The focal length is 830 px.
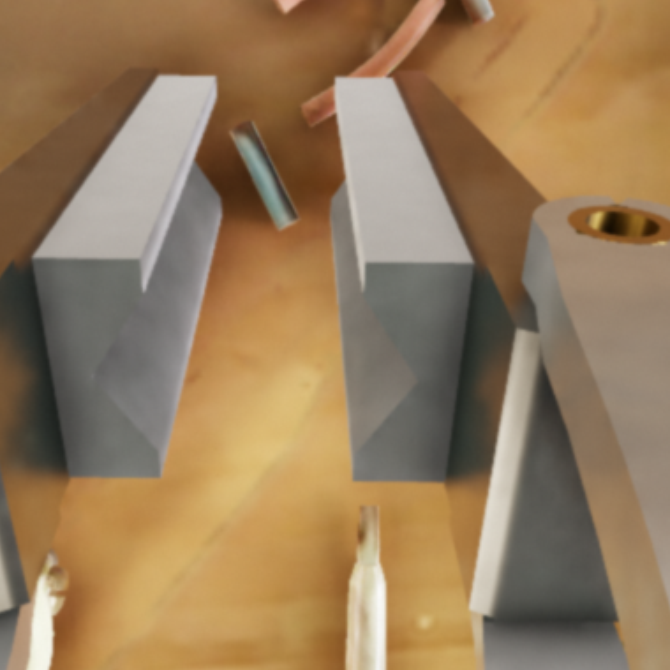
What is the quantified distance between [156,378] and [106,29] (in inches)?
2.77

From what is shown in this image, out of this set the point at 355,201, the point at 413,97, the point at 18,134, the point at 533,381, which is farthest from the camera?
the point at 18,134

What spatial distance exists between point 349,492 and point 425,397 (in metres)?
0.062

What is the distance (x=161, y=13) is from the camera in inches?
4.76

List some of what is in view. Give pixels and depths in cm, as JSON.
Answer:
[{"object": "short grey-teal cylinder", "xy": [251, 156], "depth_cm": 11.8}, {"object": "short orange-pink cylinder", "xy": [383, 67], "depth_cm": 11.9}]

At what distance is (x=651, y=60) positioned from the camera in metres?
0.124

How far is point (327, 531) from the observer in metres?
0.123

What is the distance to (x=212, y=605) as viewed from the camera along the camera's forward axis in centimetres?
12.2

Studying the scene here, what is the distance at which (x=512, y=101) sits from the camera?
0.404ft

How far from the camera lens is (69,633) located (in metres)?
0.121

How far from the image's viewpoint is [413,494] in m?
0.123

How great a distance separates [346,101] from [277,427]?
1.88 inches

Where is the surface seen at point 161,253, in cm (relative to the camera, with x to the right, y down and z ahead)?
(-1.8, -0.9, 8.7)

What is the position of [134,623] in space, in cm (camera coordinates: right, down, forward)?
(-3.0, 4.4, 12.2)

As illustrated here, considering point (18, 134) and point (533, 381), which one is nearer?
point (533, 381)

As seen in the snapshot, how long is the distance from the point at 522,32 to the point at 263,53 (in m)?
0.037

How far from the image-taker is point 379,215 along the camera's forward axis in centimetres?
6.6

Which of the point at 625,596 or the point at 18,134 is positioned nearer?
the point at 625,596
